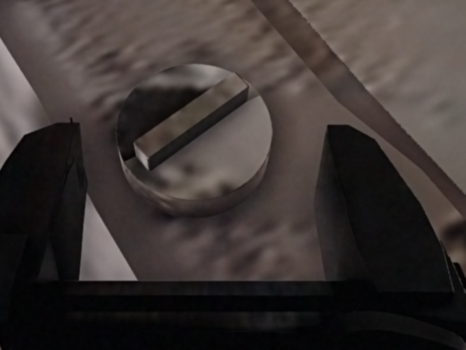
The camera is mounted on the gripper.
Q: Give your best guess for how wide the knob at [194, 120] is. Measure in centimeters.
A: 4.2 cm.
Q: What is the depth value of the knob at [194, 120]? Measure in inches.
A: 6.1 in.
